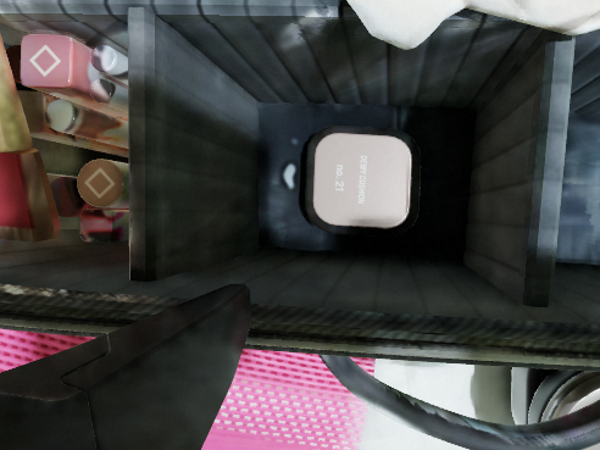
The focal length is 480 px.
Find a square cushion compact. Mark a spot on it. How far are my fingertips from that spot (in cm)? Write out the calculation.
Where the fingertips would meet: pixel (440, 317), depth: about 10.9 cm
Square cushion compact: pixel (383, 185), depth: about 26.2 cm
Ahead = object depth - fingertip depth = 26.2 - 10.9 = 15.3 cm
Right of the fingertips: about -0.9 cm
Down from the fingertips: about -4.1 cm
Straight-line distance = sqrt(ahead^2 + right^2 + down^2) = sqrt(15.3^2 + (-0.9)^2 + (-4.1)^2) = 15.9 cm
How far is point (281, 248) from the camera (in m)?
0.289
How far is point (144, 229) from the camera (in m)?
0.159
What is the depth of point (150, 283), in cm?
15.6
